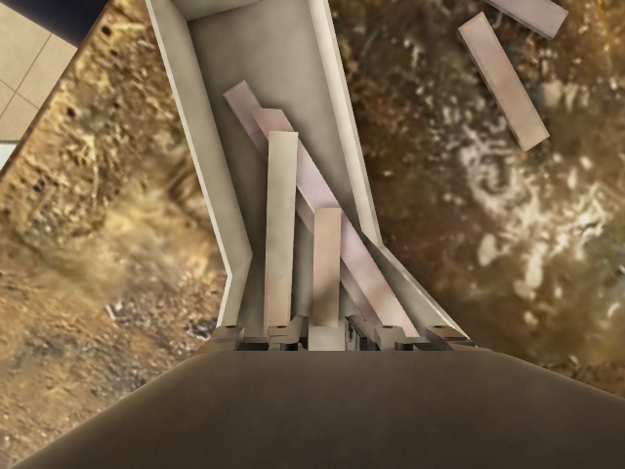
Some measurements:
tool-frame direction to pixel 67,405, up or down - down
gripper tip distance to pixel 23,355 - 0.198 m
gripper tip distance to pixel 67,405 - 0.182 m
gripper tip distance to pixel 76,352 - 0.164 m
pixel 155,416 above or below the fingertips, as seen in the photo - below
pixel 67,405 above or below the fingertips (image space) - below
